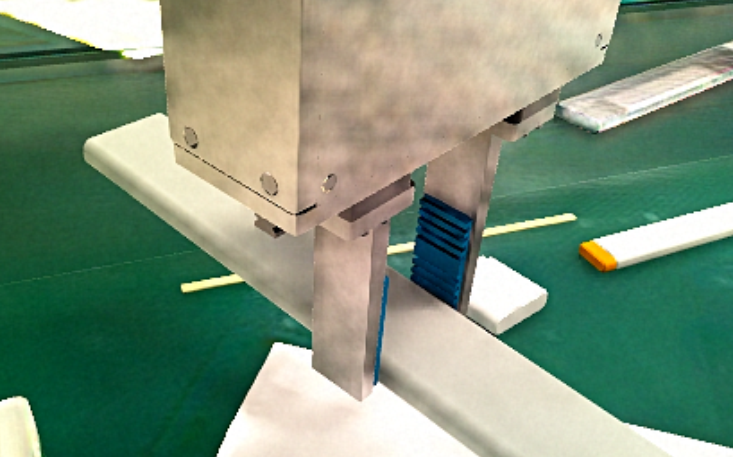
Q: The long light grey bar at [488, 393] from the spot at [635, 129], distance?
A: 424mm
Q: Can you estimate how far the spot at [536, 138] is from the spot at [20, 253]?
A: 357mm
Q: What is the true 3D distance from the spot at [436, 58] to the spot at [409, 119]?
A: 16mm
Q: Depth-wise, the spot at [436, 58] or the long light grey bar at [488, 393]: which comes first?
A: the spot at [436, 58]
